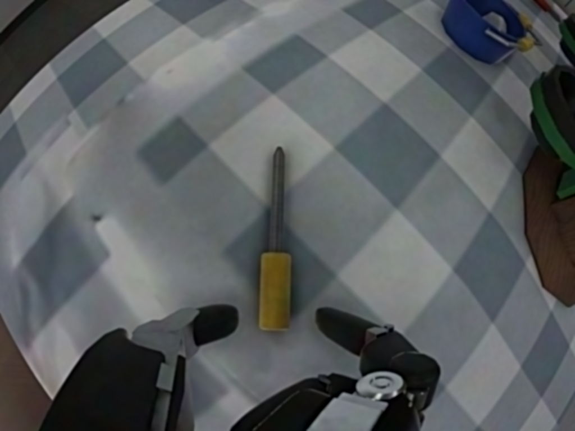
The camera sees the green ring holder @ 558,144 at a depth of 11.3 cm.
The 3D distance between the pail @ 473,41 and the green ring holder @ 558,144 comes to 13.7 cm.
Seen from the camera, of the spot at pixel 516,133 and the spot at pixel 103,273 the further one is the spot at pixel 516,133.
In camera coordinates, the pail @ 473,41 has a depth of 18.9 cm.
Of the spot at pixel 89,40 and the spot at pixel 305,396, the one with the larger depth is the spot at pixel 89,40.
As the crow flies, the spot at pixel 484,261 to the spot at pixel 502,342 is 6.3 cm.
The spot at pixel 502,342 lies at roughly 15.3 cm from the camera.
The distance separating the spot at pixel 305,396 and the spot at pixel 103,273 is roughly 14.5 cm.
